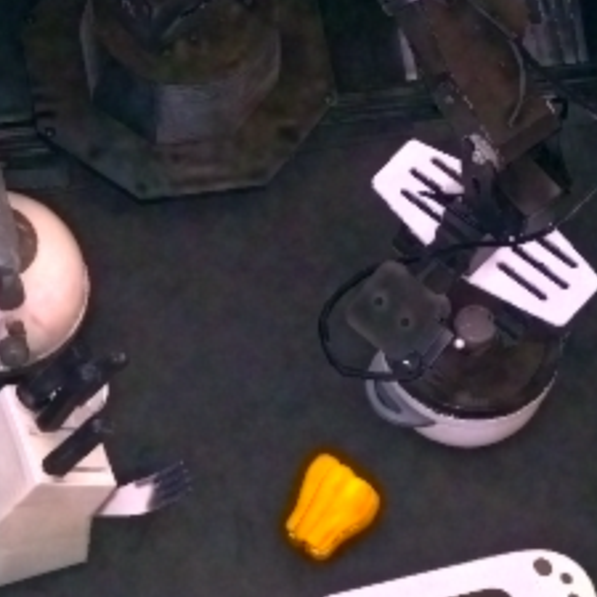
What's the depth of the point at (x=547, y=433) in this frame?
2.56 m
What's the depth of the white pot at (x=460, y=428) in this frame?
2.51 m
What's the depth of the point at (x=210, y=468) in this frame?
2.53 m
What's the depth of the point at (x=139, y=468) in this frame?
2.53 m
What's the depth of the point at (x=221, y=112) in this frame?
2.59 m
What's the depth of the point at (x=513, y=531) in this frame?
2.52 m
